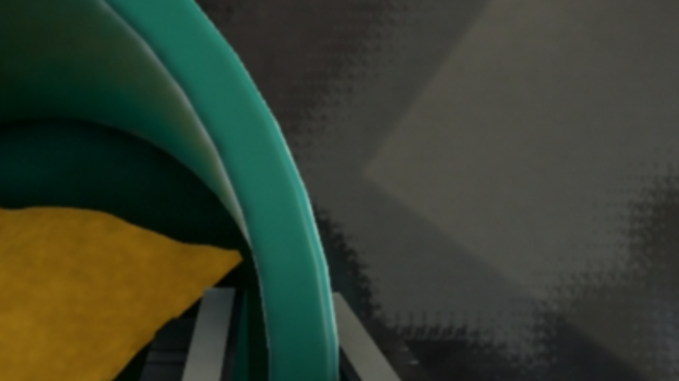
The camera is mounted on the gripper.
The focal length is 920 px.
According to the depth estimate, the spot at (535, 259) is 273 millimetres from the camera.
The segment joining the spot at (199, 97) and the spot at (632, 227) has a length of 180 millimetres.
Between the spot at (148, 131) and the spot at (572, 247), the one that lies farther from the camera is the spot at (572, 247).
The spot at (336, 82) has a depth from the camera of 285 millimetres.
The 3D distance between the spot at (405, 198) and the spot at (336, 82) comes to 42 millimetres.
